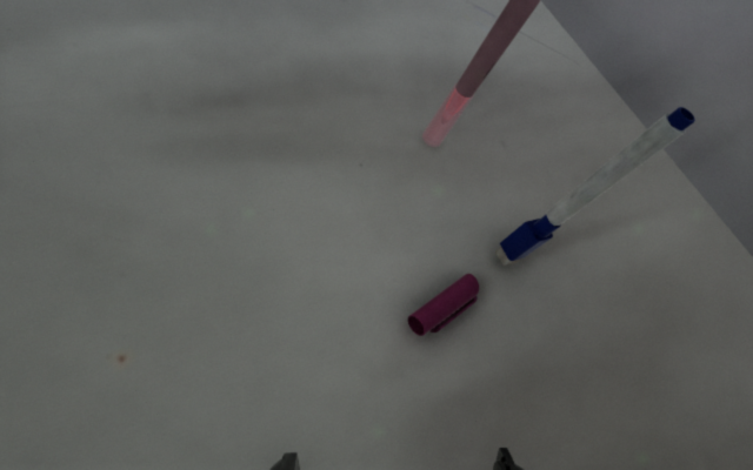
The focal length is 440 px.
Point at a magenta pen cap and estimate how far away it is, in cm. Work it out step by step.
Pixel: (447, 303)
Endpoints: (437, 294), (454, 318)
Span in the image = √((454 - 437)² + (318 - 294)²) = 29 px
Real span ≈ 1.4 cm
Distance from the camera = focal length · real span / span in the image = 440 · 1.4 / 29 = 21.2 cm
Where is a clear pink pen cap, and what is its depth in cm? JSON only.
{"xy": [455, 108], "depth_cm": 24.7}
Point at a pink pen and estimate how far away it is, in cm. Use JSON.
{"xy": [511, 28], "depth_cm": 20.6}
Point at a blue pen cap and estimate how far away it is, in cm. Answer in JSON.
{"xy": [537, 237], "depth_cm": 21.8}
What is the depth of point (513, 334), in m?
0.224
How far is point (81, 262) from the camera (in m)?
0.168
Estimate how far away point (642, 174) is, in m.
0.346
